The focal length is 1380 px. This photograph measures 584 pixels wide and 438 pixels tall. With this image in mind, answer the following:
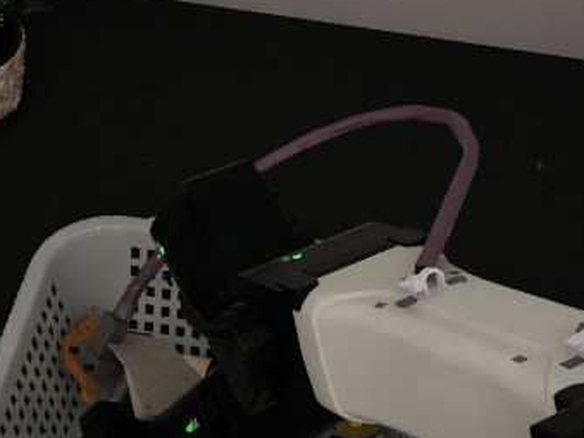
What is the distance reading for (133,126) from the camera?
108.2 centimetres

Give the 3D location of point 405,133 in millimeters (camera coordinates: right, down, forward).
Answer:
(90, -67, 1092)

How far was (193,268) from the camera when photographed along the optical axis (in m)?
0.648

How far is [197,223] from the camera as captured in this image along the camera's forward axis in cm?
64.1

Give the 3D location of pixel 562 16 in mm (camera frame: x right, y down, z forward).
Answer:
(225, -168, 1148)

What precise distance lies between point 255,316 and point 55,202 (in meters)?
0.493

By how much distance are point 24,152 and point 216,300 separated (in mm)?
458

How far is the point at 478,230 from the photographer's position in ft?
3.354

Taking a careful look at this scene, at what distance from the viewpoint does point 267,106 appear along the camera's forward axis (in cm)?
110.7

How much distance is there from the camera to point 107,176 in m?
1.042

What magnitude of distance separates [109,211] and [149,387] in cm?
34.0

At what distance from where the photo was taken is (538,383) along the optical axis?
40.5 centimetres

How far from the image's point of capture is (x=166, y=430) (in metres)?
0.661
